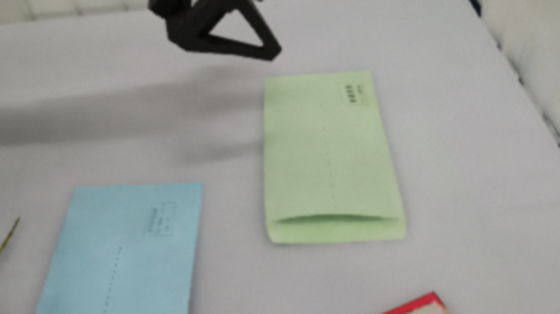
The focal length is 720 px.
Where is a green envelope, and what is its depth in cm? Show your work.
Position in the image: (310, 140)
Edges: (264, 163), (390, 154)
Size in the image = √((390 - 264)² + (163 - 154)²) = 126 px
Real size ≈ 11.1 cm
Depth = focal length · real size / size in the image = 720 · 11.1 / 126 = 63.4 cm
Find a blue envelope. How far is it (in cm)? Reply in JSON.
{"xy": [114, 238], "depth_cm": 55.8}
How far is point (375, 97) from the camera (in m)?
0.702
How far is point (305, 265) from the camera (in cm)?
55.5
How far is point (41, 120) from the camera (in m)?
0.688
